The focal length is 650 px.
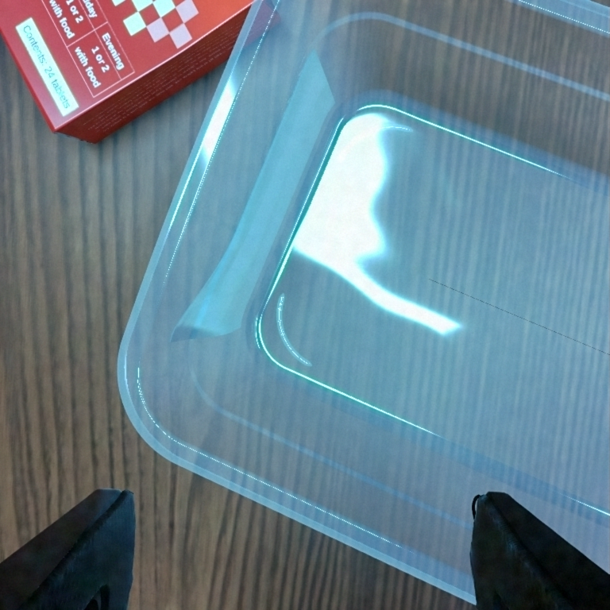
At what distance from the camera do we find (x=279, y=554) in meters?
0.258

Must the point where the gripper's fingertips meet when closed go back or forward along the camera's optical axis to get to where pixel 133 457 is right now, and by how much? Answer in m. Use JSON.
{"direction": "forward", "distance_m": 0.168}

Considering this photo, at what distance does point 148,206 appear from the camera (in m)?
0.257

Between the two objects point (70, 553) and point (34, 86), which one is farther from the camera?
point (34, 86)

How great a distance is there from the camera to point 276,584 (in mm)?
259

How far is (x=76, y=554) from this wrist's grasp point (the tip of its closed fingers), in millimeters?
36

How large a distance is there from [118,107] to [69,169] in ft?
0.123

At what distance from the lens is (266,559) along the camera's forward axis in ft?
0.848

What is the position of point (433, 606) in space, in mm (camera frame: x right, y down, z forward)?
(50, 117, 252)

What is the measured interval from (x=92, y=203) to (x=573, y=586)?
235 mm

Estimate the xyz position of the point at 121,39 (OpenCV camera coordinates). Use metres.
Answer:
(-0.063, -0.092, 0.225)

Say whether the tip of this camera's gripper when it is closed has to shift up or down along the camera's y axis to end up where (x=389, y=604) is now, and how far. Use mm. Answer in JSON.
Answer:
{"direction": "down", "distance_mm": 84}

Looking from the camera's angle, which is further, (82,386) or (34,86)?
(82,386)

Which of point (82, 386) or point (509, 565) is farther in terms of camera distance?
point (82, 386)

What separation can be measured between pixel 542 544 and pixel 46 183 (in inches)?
9.48

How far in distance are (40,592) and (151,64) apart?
19.8 cm

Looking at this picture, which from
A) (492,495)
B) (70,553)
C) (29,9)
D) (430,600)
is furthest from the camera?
(430,600)

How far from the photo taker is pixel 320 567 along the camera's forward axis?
0.256m

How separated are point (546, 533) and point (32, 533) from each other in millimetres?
248

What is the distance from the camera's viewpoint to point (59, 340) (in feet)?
0.867

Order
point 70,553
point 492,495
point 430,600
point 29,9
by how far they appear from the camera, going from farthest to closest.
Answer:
point 430,600 > point 29,9 > point 492,495 > point 70,553

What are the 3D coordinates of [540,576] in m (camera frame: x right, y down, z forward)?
(0.024, 0.028, 0.067)

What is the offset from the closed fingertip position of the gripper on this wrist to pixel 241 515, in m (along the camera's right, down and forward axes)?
(-0.025, 0.052, 0.164)

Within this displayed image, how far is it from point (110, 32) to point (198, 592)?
0.215m

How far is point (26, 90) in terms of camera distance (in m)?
0.261

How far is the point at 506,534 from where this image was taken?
77 millimetres

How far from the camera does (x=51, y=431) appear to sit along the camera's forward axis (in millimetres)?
266
